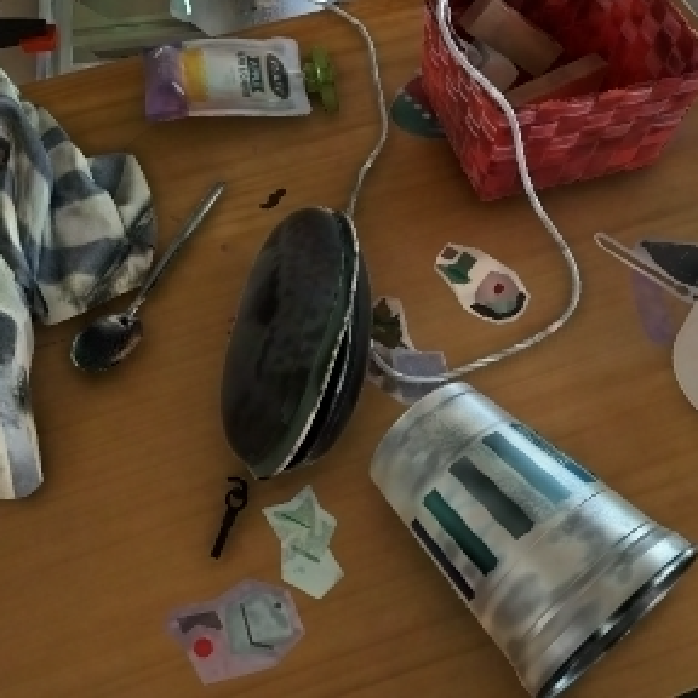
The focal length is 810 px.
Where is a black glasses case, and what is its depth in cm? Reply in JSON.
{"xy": [313, 372], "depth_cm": 38.3}
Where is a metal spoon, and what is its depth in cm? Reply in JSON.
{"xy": [98, 347], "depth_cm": 46.5}
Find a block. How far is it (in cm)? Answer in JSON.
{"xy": [502, 37], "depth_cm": 53.1}
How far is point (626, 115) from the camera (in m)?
0.462
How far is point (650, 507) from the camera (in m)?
0.413
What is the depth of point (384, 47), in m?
0.593
